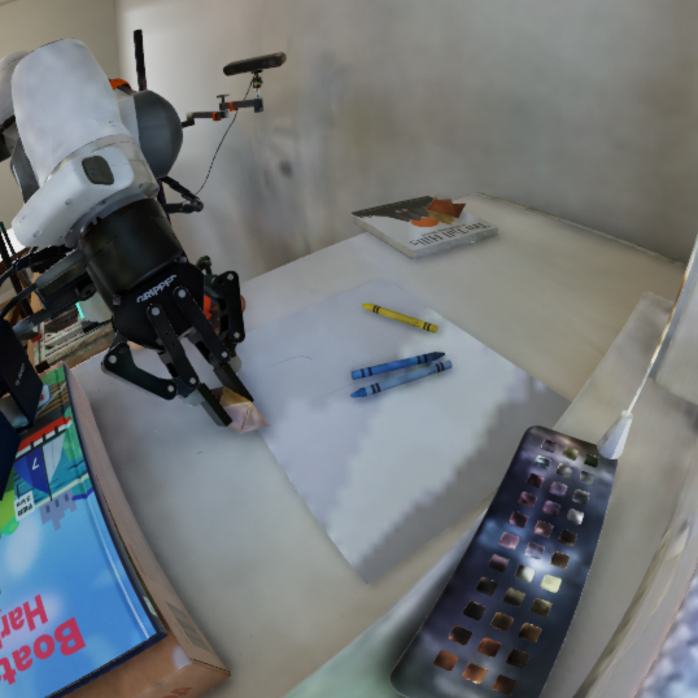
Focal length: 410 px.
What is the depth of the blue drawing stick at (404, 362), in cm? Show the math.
Actual size ~ 8.6 cm
Opposite edges: (351, 375), (444, 353)
Size in the image = sqrt((444 - 351)**2 + (375 - 353)**2) = 96 px
Depth = focal length * actual size / size in the image = 410 * 8.6 / 96 = 36.7 cm
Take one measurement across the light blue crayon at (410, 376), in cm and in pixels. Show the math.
Actual size ~ 9.2 cm
Opposite edges: (350, 396), (451, 363)
Size in the image = sqrt((451 - 350)**2 + (396 - 363)**2) = 106 px
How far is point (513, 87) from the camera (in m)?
0.615
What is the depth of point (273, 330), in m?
0.401
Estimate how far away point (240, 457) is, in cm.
27.4
